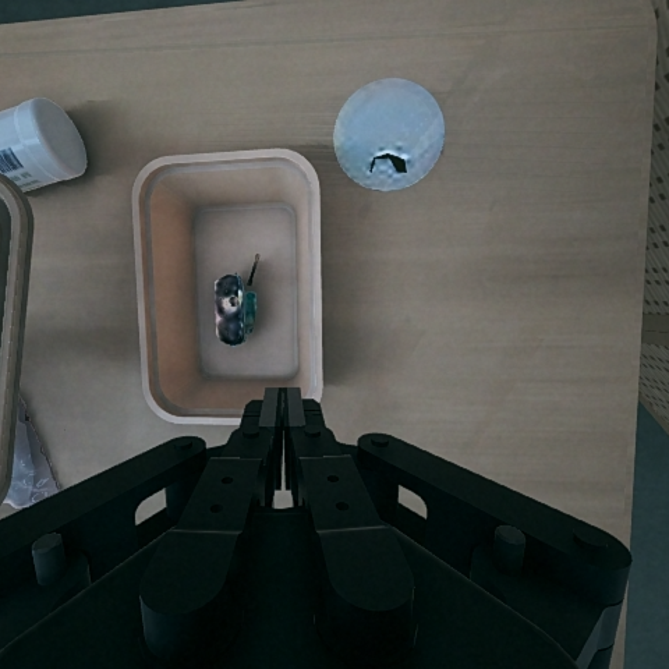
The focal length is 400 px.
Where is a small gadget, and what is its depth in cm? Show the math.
Pixel: (233, 326)
Edges: (235, 275), (235, 345)
Size in pixels = 345 − 275 = 70 px
Actual size ≈ 4.7 cm
Distance = focal length × actual size ÷ size in pixels = 400 × 4.7 ÷ 70 = 26.9 cm
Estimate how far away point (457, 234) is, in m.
0.283
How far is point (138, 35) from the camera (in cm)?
29.7
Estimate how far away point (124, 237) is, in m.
0.313
